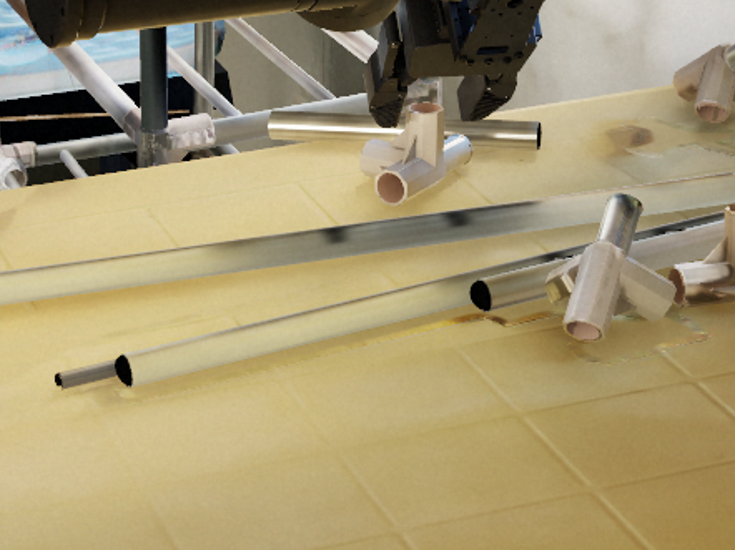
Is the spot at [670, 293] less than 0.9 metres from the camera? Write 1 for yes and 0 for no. 0
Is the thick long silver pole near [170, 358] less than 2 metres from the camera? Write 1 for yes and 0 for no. 1
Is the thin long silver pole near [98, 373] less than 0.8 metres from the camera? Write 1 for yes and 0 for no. 0
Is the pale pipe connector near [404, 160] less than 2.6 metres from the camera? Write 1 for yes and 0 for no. 1
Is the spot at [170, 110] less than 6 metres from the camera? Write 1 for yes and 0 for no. 1
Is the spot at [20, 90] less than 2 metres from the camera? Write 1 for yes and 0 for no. 0
